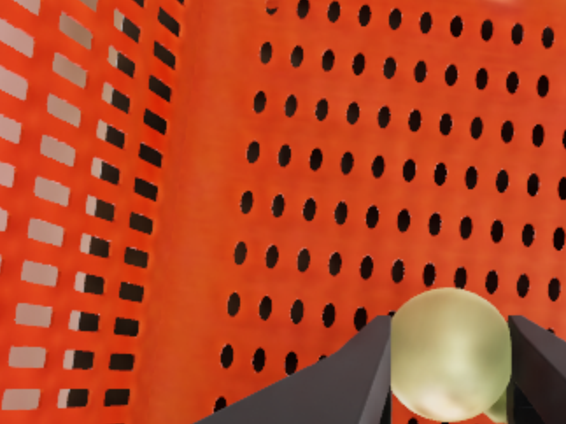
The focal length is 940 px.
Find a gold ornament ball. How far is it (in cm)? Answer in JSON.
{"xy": [451, 326], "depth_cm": 16.1}
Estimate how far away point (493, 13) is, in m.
0.213
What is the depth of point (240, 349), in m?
0.204
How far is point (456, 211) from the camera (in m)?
0.209
